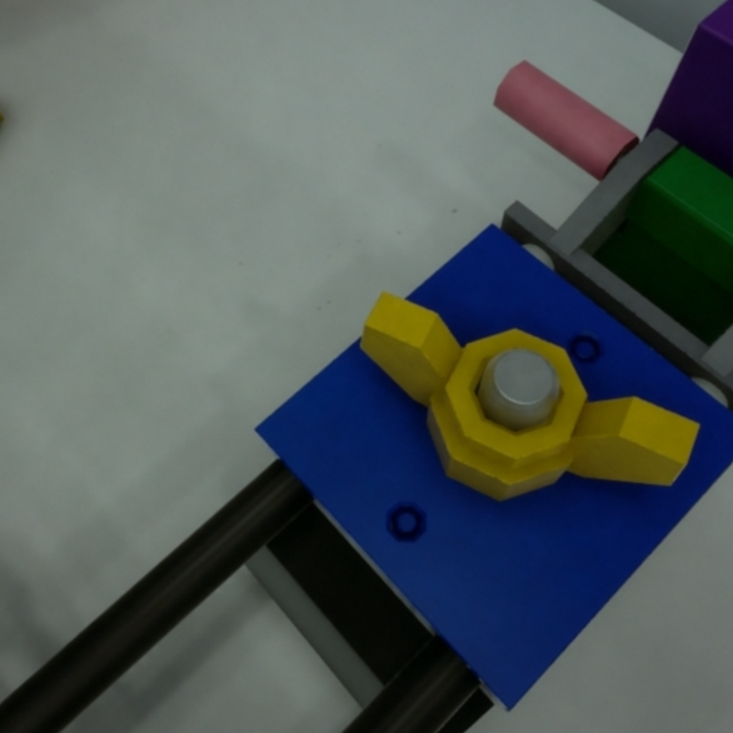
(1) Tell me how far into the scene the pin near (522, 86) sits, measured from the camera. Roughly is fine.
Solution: 21 centimeters
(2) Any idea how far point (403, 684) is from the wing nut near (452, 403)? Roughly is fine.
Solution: 7 centimeters
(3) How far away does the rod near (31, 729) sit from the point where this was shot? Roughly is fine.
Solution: 16 centimeters
